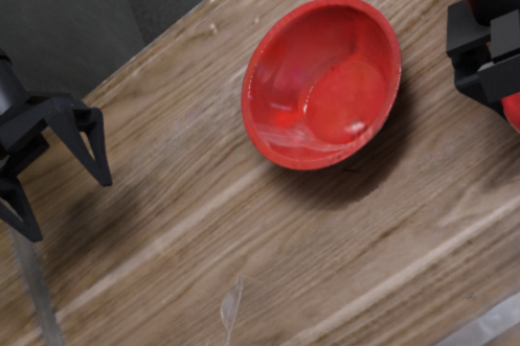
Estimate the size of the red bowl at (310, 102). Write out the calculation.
True size ≈ 16.5 cm
Edge pixels: (279, 166), (363, 0)
Size in pixels = √((363 - 279)² + (166 - 0)²) = 186 px
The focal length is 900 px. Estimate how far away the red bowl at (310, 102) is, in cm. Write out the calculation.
Distance from the camera = focal length · true size / size in pixels = 900 · 16.5 / 186 = 79.8 cm
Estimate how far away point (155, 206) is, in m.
0.933
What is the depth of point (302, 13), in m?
0.825
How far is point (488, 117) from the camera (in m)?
0.776
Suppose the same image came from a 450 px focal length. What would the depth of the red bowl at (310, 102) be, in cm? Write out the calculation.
Distance from the camera = focal length · true size / size in pixels = 450 · 16.5 / 186 = 39.9 cm
